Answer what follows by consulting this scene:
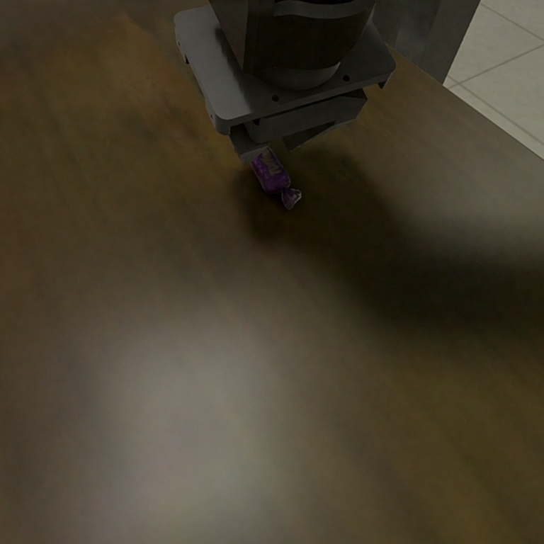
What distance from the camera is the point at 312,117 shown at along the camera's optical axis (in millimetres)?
211

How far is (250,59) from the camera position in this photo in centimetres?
15.5

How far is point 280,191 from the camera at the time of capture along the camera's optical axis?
290 mm

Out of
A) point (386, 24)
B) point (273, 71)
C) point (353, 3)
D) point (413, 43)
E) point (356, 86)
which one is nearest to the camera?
point (353, 3)

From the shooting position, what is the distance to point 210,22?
0.627 feet

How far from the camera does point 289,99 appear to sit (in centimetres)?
18.7

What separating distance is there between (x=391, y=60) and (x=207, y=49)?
0.096 meters

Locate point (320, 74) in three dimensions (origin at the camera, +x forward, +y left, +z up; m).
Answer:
(0.183, -0.023, 0.095)

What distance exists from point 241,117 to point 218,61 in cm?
3.2

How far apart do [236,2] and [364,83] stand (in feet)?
0.277

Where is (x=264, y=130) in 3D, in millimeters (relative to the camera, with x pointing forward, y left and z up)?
(199, 4, 74)

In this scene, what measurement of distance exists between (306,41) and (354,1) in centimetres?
2.2

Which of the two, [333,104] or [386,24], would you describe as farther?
[386,24]

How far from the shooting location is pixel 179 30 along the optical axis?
187 millimetres

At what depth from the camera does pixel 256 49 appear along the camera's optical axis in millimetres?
150

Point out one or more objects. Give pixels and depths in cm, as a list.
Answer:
- purple candy [270, 177]: 28.4 cm

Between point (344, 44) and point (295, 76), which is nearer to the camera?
point (344, 44)

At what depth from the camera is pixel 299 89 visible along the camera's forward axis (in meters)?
0.189
